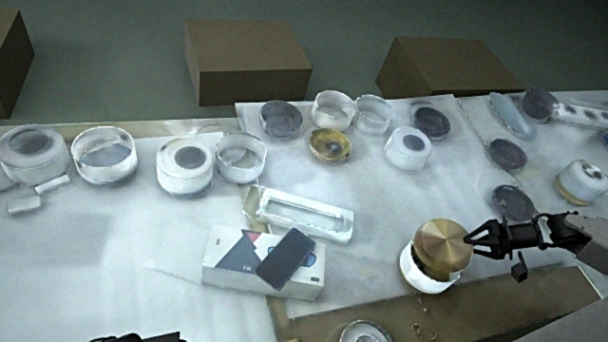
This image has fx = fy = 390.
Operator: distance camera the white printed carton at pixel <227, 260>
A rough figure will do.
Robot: approx. 0.9 m
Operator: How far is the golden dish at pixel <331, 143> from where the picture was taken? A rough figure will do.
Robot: approx. 1.3 m
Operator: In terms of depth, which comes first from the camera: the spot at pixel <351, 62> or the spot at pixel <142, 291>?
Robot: the spot at pixel <142, 291>
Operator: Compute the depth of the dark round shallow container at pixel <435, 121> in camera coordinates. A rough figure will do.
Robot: approx. 1.5 m
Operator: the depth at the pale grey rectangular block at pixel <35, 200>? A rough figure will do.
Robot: approx. 0.9 m
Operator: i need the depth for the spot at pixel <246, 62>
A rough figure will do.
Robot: approx. 1.7 m
